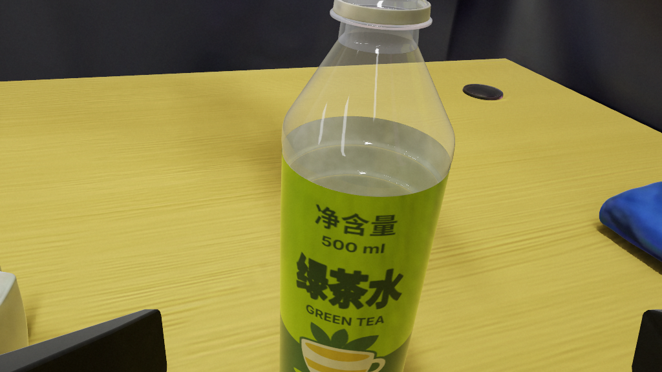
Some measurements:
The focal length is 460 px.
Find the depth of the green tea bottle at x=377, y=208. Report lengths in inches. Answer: Approximately 5.9 in.
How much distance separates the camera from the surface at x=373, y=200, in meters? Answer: Approximately 0.149 m.
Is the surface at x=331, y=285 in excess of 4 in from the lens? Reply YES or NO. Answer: YES.
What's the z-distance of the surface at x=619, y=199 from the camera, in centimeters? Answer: Approximately 37.7 cm.
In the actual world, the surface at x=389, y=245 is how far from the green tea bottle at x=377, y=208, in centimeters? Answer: Approximately 1.7 cm.
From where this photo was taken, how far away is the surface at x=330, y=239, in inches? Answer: Approximately 6.3 in.
